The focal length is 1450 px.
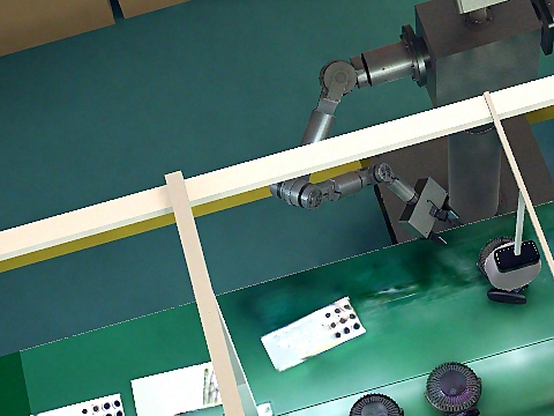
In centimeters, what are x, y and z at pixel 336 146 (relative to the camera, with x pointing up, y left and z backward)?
(14.7, -14.2, -347.0)

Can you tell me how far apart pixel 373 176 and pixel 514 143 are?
96.3cm

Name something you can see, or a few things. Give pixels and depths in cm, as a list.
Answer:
- black fan [450,399]: 404.5 cm
- white sheet [337,327]: 421.7 cm

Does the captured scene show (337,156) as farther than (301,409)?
No

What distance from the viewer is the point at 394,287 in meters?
4.26

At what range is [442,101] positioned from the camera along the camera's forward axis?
3.87 m

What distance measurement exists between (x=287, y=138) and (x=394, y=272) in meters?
1.20

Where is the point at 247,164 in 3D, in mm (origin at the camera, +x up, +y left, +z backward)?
(103, 70, -3474)

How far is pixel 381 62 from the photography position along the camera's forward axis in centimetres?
375.0

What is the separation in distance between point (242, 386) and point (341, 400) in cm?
39.5

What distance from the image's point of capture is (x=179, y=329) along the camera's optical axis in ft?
14.01

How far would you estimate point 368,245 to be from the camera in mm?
5127

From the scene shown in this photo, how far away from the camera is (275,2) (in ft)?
18.45

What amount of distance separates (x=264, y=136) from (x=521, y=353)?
1.59m

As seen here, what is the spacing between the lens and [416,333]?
13.734ft

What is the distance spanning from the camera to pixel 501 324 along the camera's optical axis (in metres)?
4.17

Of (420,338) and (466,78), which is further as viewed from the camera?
(420,338)

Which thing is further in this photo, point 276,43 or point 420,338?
point 276,43
